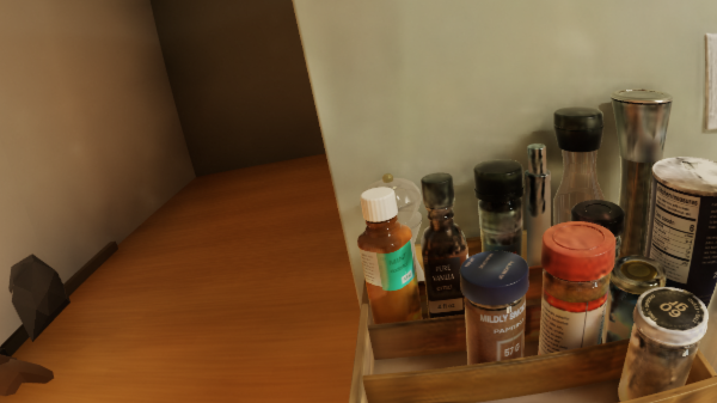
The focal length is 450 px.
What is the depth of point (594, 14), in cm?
36.4
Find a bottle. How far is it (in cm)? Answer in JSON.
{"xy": [380, 266], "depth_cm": 36.8}
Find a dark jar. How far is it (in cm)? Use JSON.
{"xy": [494, 179], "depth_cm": 38.5}
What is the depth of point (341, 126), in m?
0.448
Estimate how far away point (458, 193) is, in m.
0.467
